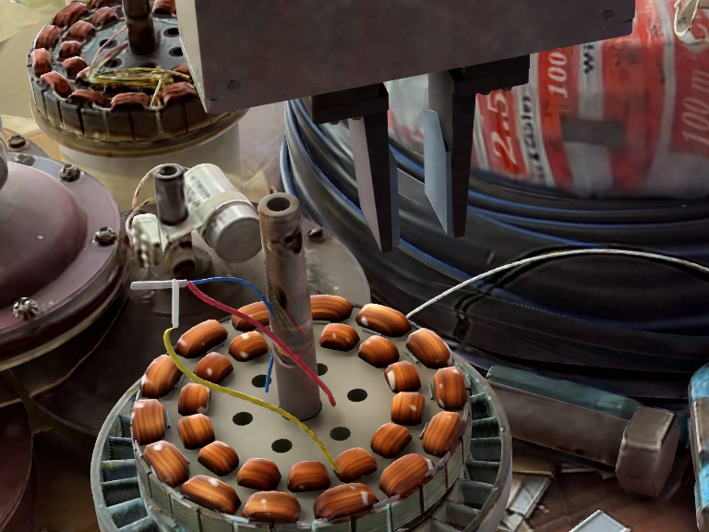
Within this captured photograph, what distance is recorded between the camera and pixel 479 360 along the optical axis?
3.358 feet

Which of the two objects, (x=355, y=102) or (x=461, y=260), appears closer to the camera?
(x=355, y=102)

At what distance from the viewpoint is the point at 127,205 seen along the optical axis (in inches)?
43.87

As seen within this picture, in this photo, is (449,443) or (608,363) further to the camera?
(608,363)

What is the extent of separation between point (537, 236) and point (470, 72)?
280mm

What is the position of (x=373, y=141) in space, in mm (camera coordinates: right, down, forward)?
(7, -43, 715)

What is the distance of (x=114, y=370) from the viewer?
96.1 centimetres

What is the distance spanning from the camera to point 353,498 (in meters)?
0.690

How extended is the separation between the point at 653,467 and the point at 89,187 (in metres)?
0.310

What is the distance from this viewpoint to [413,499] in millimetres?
700

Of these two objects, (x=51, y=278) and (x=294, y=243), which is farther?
(x=51, y=278)

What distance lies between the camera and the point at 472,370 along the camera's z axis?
77.5 centimetres

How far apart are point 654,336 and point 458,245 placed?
0.105m

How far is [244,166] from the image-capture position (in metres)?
1.176

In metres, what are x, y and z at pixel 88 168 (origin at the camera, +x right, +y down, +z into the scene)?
(-0.144, -0.053, 1.109)

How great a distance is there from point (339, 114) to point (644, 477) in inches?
12.39

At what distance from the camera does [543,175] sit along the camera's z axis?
98.7cm
